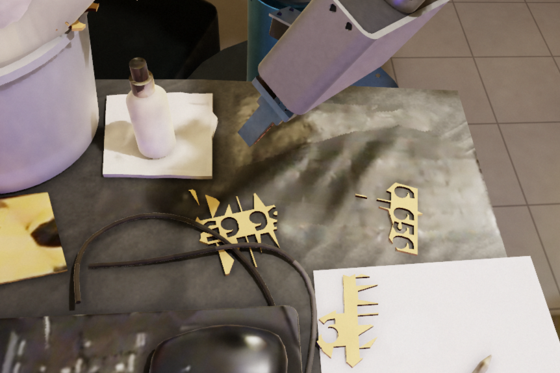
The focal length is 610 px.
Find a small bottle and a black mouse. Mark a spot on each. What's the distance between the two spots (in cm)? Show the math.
Small bottle: pixel (145, 126), depth ≈ 54.7 cm
Black mouse: pixel (177, 365), depth ≈ 42.3 cm
Gap in the image plane ≈ 17.3 cm
Depth gap = 54.7 - 42.3 = 12.4 cm
Straight-line distance = √(gap in the image plane² + depth gap²) = √(17.3² + 12.4²) = 21.3 cm
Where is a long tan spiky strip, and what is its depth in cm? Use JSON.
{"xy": [342, 327], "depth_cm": 49.5}
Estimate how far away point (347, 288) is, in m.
0.517
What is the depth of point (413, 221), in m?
0.569
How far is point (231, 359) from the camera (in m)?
0.420
